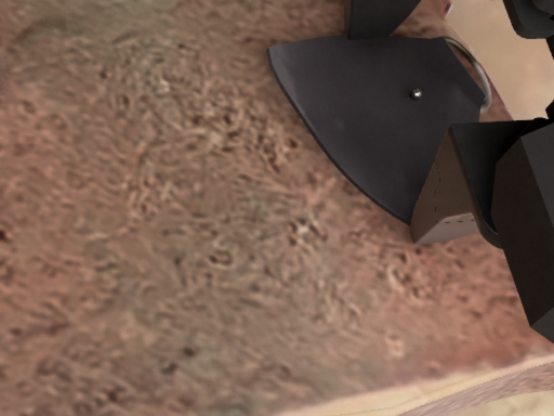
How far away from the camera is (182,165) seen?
38.4 centimetres

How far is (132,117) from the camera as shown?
386mm

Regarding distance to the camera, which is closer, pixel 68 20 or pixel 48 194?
pixel 48 194

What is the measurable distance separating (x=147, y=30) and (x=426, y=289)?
99 mm

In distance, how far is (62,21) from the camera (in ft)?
1.286

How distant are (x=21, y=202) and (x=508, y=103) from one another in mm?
193

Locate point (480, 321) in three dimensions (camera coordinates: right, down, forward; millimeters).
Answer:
(53, 29, 395)

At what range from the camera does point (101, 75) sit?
38.8cm

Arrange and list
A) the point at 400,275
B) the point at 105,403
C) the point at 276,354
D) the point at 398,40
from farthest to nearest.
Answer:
the point at 398,40 → the point at 400,275 → the point at 276,354 → the point at 105,403

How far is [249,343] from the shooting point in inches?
14.44

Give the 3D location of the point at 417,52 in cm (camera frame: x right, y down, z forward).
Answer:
(3.9, -4.3, 42.2)

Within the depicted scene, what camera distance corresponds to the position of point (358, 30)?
0.416 metres

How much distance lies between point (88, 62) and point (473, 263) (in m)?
0.113

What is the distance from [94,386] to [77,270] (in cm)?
2.9

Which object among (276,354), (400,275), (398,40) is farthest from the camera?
(398,40)

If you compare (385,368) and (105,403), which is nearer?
(105,403)

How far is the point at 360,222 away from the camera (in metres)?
0.396

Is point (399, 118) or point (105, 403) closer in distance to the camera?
point (105, 403)

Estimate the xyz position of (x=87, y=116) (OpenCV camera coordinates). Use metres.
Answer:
(-0.047, -0.023, 0.381)

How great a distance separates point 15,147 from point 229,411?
3.22 inches

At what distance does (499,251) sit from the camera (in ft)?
1.341

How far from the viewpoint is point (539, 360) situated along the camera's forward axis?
397 millimetres
